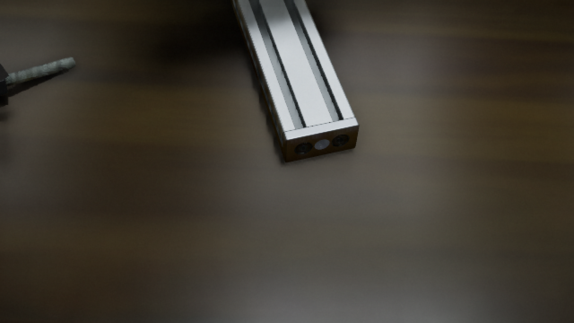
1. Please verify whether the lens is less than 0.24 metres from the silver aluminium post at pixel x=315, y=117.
No
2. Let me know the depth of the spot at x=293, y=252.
0.479 metres
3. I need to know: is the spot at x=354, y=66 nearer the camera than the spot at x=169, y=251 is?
No
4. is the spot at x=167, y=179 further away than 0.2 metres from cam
Yes
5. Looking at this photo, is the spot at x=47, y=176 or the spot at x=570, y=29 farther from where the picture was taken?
The spot at x=570, y=29
